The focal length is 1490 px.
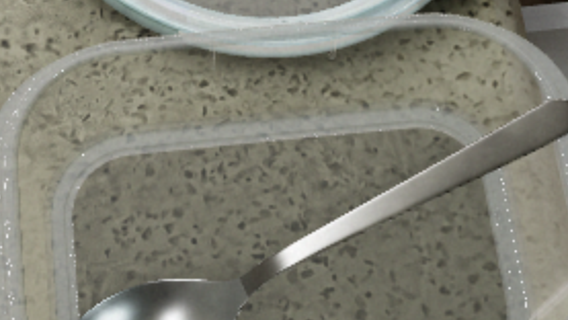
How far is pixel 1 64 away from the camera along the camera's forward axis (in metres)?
0.554

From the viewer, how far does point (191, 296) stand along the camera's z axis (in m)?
0.513

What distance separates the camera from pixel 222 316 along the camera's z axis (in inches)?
19.92

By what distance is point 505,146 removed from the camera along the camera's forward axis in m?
0.490

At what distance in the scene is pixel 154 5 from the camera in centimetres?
55.5

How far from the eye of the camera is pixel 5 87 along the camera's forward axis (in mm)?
550
